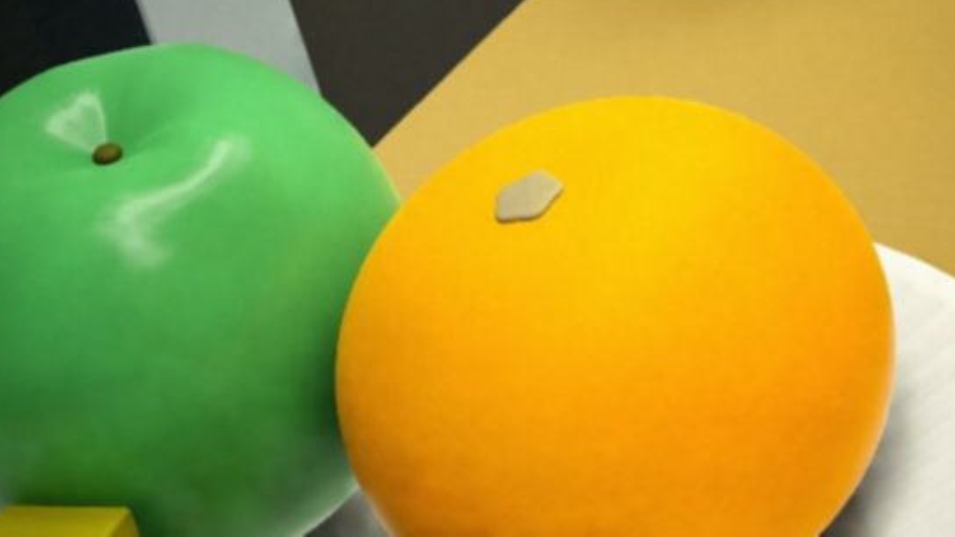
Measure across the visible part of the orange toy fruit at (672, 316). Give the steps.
Physical span ≈ 7.4 cm
Edge pixels: (344, 316), (893, 316)
Apparent span = 893 - 344 = 549 px
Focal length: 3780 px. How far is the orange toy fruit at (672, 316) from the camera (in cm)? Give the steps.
Distance from the camera = focal length * physical span / apparent span = 3780 * 7.4 / 549 = 51.0 cm
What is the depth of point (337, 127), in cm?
54.7
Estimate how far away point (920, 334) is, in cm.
54.0
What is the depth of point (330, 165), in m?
0.538
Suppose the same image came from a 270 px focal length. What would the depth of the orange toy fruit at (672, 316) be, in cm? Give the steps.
Distance from the camera = focal length * physical span / apparent span = 270 * 7.4 / 549 = 3.6 cm
